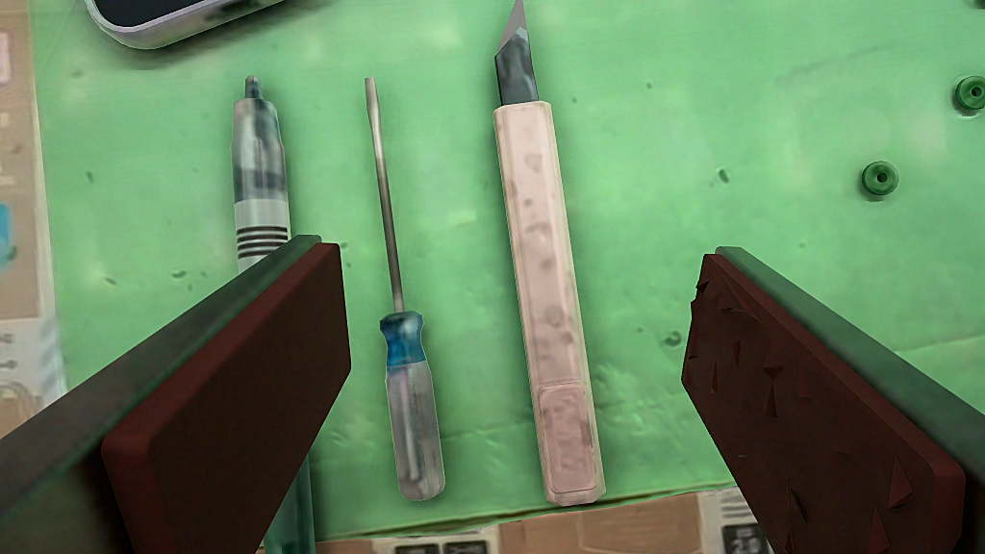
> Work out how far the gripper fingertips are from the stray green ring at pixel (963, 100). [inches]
6.5 inches
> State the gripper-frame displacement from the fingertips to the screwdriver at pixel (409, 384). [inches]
Left 1.1 inches, down 1.8 inches, forward 1.9 inches
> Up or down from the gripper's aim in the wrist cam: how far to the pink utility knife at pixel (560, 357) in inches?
Down 1.6 inches
